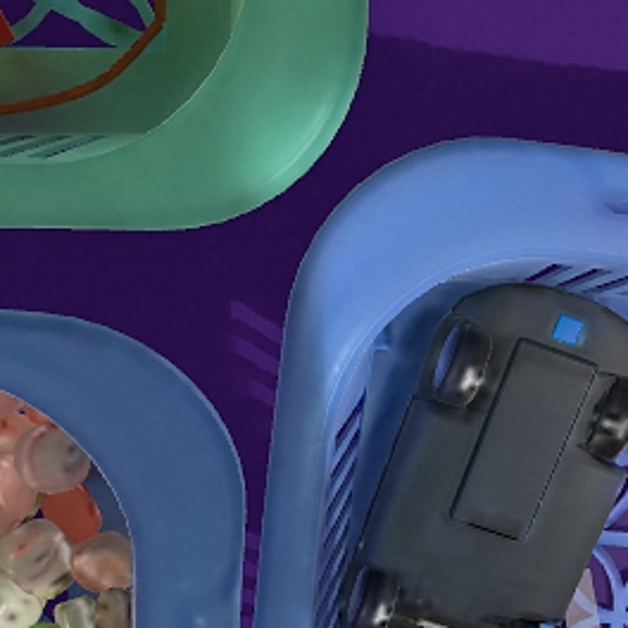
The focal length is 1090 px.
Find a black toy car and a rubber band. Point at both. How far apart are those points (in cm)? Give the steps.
Black toy car: at (491, 457), depth: about 15.3 cm
Rubber band: at (129, 55), depth: about 14.9 cm
Offset across the image: about 7.4 cm
Depth offset = 15.3 - 14.9 = 0.4 cm
Total distance = sqrt(offset across the image^2 + depth offset^2) = sqrt(7.4^2 + 0.4^2) = 7.4 cm
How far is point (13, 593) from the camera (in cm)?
16.7
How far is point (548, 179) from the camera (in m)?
0.119
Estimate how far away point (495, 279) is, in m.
0.152
